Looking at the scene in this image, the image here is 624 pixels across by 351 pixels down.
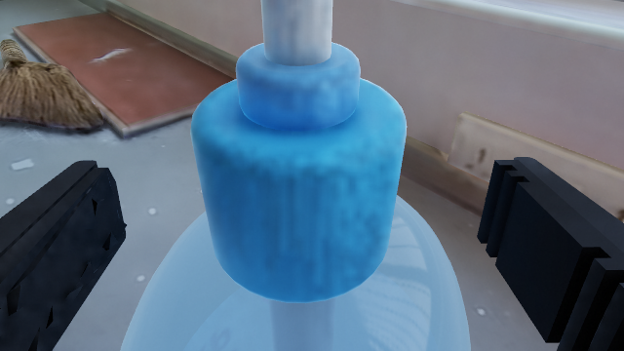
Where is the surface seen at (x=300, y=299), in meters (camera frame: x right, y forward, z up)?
(-0.002, 0.067, -0.021)

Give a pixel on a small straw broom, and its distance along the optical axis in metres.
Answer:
(63, 106), 0.550 metres

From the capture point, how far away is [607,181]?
0.989 feet

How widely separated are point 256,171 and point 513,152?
348 mm

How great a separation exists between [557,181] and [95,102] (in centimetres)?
61.5

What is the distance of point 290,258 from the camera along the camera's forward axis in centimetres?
6.1

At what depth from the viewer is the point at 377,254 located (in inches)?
2.74

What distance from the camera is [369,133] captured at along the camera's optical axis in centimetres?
5.7

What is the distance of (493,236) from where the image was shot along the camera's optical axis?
6.8cm

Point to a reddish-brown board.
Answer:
(154, 93)

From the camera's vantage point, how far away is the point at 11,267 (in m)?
0.045

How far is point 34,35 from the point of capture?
2.664 feet

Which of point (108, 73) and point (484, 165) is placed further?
point (108, 73)

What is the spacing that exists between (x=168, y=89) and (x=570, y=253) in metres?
0.620

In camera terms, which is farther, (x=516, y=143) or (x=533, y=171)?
(x=516, y=143)

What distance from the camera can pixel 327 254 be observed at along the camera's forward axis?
0.061 meters

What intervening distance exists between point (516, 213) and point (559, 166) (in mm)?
312

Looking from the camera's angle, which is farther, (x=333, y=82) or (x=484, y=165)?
(x=484, y=165)

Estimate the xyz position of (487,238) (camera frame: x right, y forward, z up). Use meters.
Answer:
(0.032, 0.072, -0.011)
